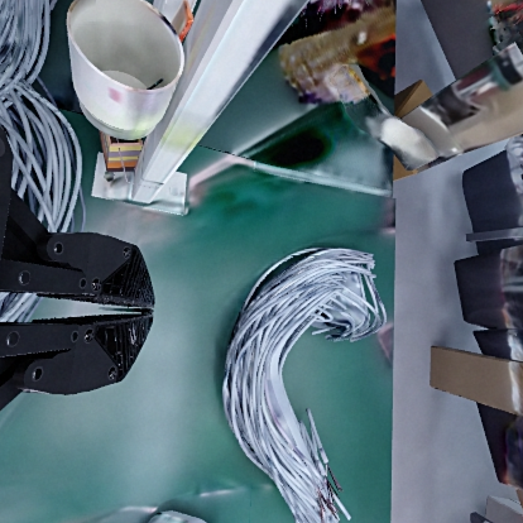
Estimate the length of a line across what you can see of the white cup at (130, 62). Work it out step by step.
Actual size: about 8.0 cm
Edge pixels: (72, 69), (184, 57)
Size in pixels = sqrt((184 - 72)^2 + (69 - 57)^2) = 113 px
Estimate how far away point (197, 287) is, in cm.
57.6
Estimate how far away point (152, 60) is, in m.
0.28
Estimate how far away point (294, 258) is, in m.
0.67
